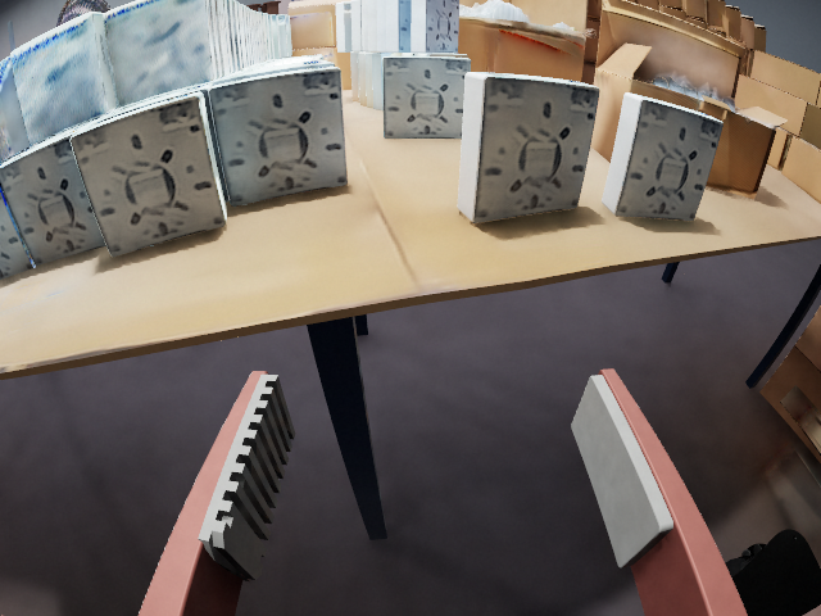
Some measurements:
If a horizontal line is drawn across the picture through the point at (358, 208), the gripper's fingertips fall below it.
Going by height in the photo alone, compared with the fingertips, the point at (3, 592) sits lower.
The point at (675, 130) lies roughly 247 millimeters from the fingertips.
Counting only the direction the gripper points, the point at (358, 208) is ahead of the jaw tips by 171 millimeters.
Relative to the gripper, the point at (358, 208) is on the left.
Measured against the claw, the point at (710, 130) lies right.
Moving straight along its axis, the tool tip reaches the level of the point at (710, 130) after 169 millimeters.
